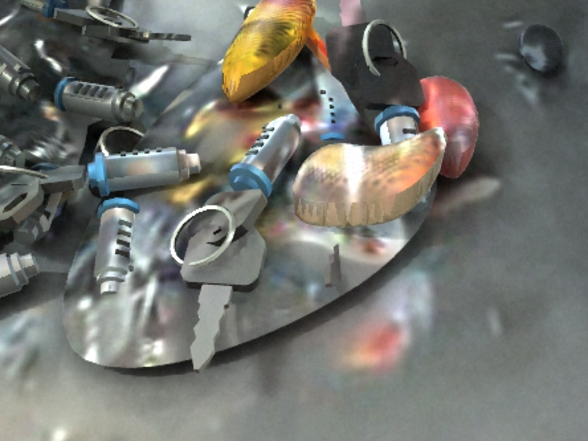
### Which is closer to where the photo was taken from, the surface at (534, 338) or the surface at (485, 1)?
a: the surface at (485, 1) b: the surface at (534, 338)
b: the surface at (534, 338)

### Quick one: depth of the surface at (77, 196)?
a: 26.6 centimeters b: 9.7 centimeters c: 16.1 centimeters d: 44.0 centimeters
a: 26.6 centimeters

### closest to cam between the surface at (249, 265) and the surface at (256, 52)?
a: the surface at (249, 265) b: the surface at (256, 52)
a: the surface at (249, 265)

### Kindly provide the distance between the surface at (256, 52) and the surface at (454, 188).
a: 8.6 centimeters b: 5.3 centimeters c: 3.2 centimeters d: 2.0 centimeters
a: 8.6 centimeters

### How far back from the lens is the surface at (454, 188)?
a: 13.2 centimeters b: 26.1 centimeters
b: 26.1 centimeters

### how far away is the surface at (485, 1) from the surface at (77, 196)
a: 38.3 centimeters b: 18.7 centimeters c: 9.2 centimeters d: 78.1 centimeters
b: 18.7 centimeters

### In this picture, how far from the camera is the surface at (245, 178)?
a: 11.0 centimeters b: 24.1 centimeters
b: 24.1 centimeters

